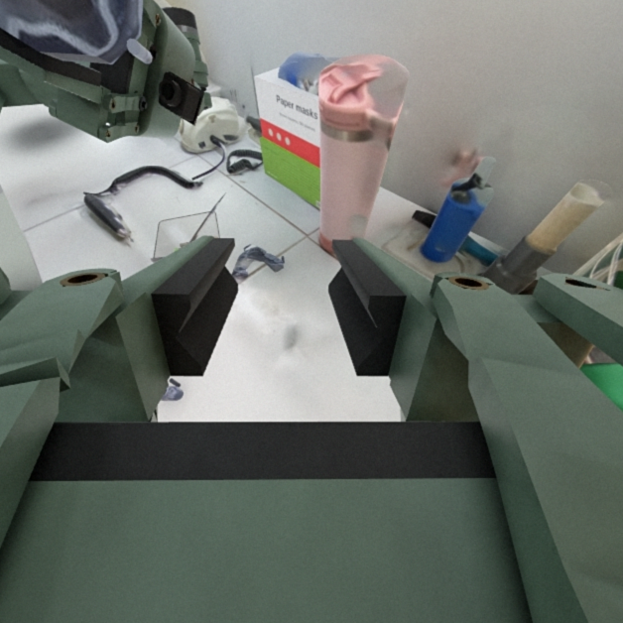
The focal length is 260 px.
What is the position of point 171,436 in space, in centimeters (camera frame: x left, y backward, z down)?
(1.3, -2.3, 1.1)

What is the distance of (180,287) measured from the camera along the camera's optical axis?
0.052m

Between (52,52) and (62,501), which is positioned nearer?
(62,501)

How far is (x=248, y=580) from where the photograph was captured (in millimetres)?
15

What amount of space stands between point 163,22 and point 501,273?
44.4 cm

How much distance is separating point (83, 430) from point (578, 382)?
44 mm

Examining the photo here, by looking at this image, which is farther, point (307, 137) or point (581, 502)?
point (307, 137)

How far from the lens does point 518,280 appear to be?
36.2 centimetres

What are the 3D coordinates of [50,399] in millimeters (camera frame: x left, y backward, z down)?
(23, -22, 8)

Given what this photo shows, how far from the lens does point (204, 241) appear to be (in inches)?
3.28

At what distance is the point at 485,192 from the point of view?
33.1 centimetres

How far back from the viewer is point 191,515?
0.058 feet

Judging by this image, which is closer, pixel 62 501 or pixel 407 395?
pixel 62 501

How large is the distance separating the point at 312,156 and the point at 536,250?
1.125 feet

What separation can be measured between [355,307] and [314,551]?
0.063 m

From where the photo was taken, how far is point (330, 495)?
20 millimetres

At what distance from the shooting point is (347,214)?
36.6cm
